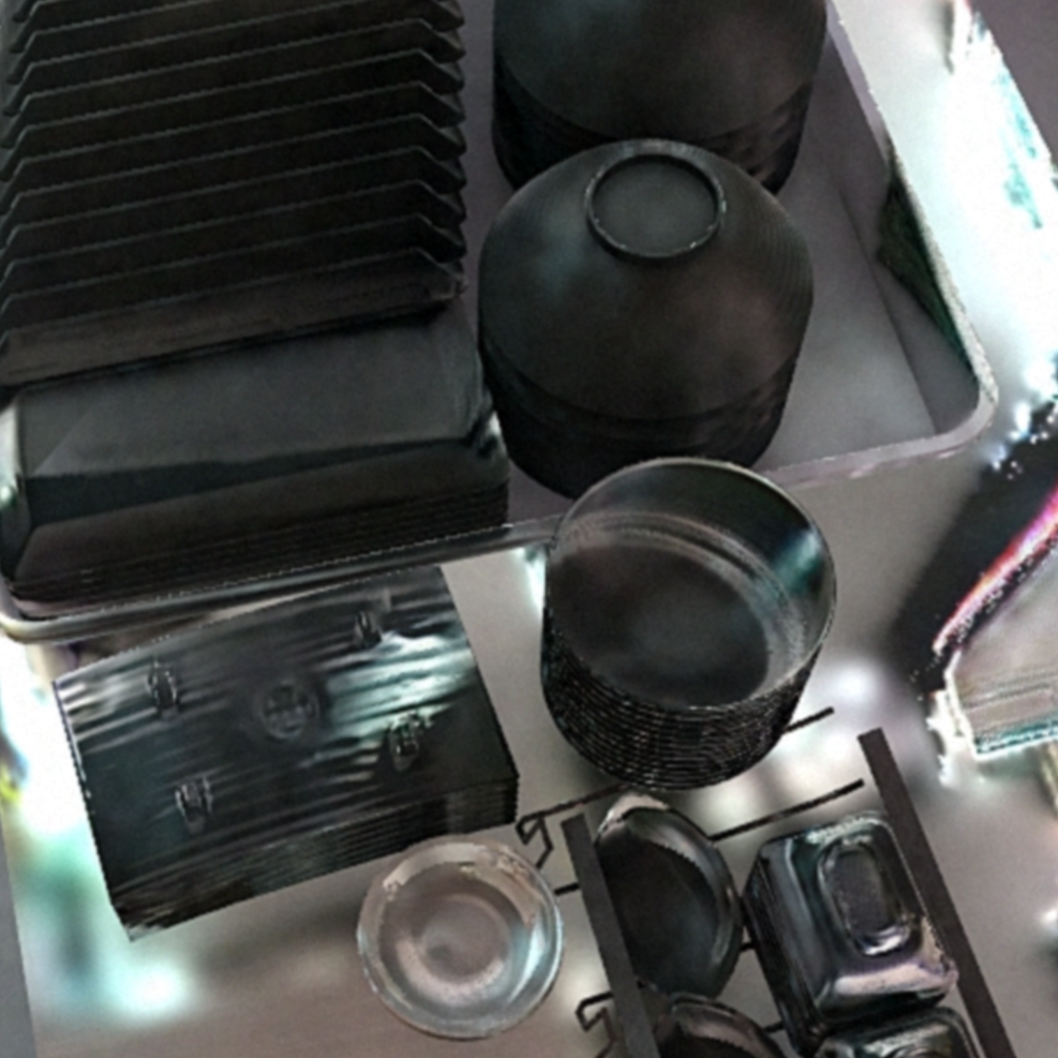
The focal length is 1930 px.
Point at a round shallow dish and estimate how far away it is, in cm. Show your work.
Position in the image: (479, 957)
Opposite edges: (358, 934), (563, 934)
Span in pixels = 563 - 358 = 205 px
Actual span ≈ 10.2 cm
Distance from the camera = focal length · actual span / span in pixels = 1930 · 10.2 / 205 = 96.0 cm
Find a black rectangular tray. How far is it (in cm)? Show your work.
Position in the image: (306, 712)
Opposite edges: (81, 788), (477, 665)
Span in pixels = √((477 - 81)² + (788 - 665)²) = 415 px
Actual span ≈ 21.0 cm
Distance from the camera = focal length · actual span / span in pixels = 1930 · 21.0 / 415 = 97.7 cm
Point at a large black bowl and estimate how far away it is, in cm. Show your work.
Position in the image: (617, 47)
Opposite edges: (494, 19), (826, 19)
Span in pixels = 826 - 494 = 332 px
Actual span ≈ 19.0 cm
Distance from the camera = focal length · actual span / span in pixels = 1930 · 19.0 / 332 = 110.5 cm
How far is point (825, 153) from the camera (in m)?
1.196
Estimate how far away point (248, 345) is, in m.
1.061
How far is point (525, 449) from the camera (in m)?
1.090
